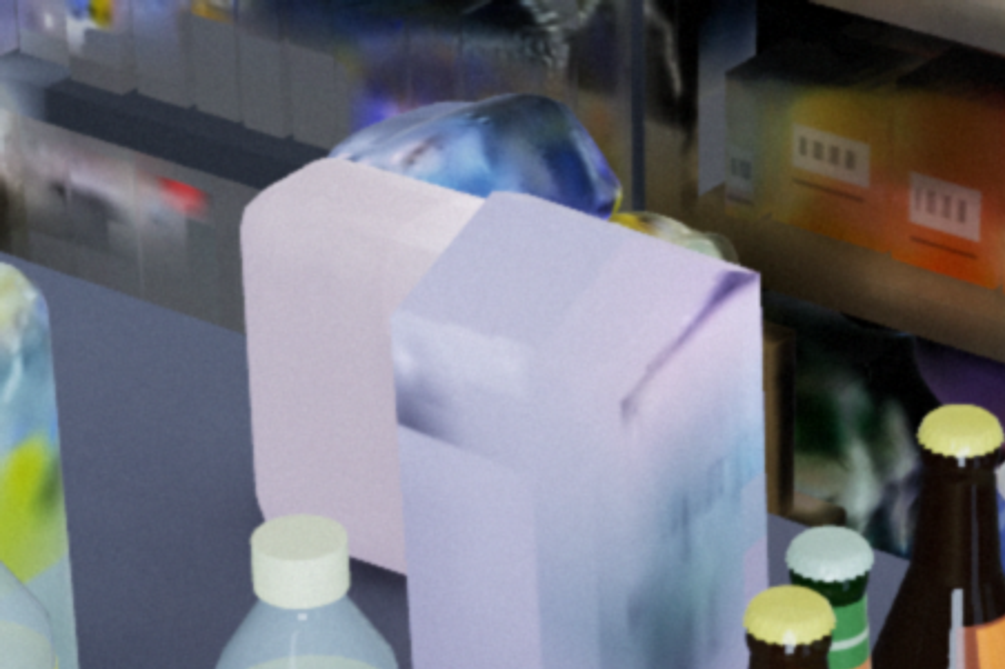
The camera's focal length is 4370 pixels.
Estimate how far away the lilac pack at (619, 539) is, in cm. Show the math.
Physical size ≈ 15.0 cm
Endpoints: (405, 545), (766, 535)
Size in the image = √((766 − 405)² + (545 − 535)²) = 361 px
Distance = focal length × physical size / size in the image = 4370 × 15.0 / 361 = 181.6 cm
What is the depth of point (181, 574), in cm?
204.5
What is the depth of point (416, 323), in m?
1.744
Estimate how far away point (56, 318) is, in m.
2.272
